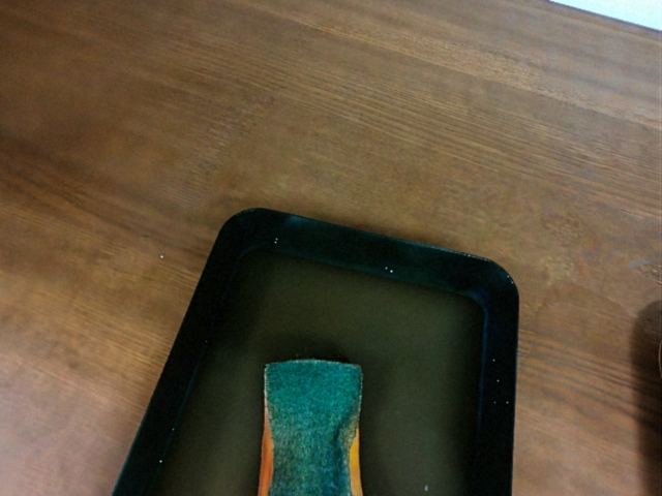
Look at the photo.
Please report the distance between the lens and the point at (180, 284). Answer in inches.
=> around 12.0 in
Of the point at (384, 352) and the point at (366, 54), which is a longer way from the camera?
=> the point at (366, 54)
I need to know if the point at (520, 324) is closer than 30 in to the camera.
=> yes
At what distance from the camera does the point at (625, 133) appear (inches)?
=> around 15.3 in
